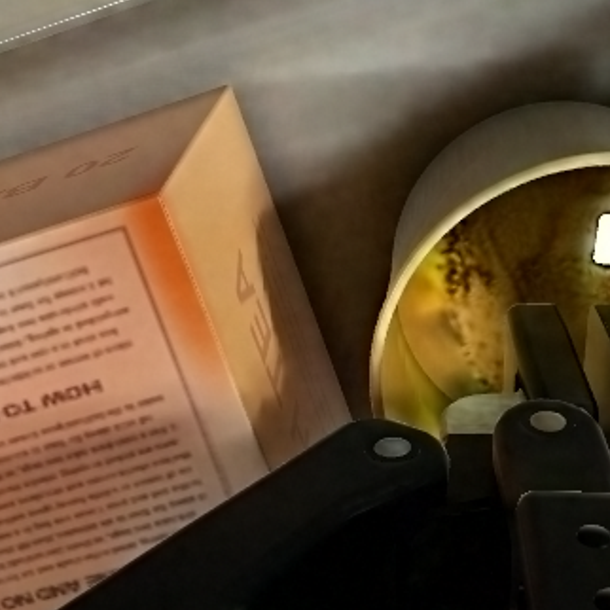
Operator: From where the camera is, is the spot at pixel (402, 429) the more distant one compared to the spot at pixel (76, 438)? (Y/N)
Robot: N
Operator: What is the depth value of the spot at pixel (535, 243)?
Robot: 202 millimetres
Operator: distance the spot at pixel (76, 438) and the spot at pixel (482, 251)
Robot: 88 millimetres
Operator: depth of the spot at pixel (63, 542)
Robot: 159 millimetres
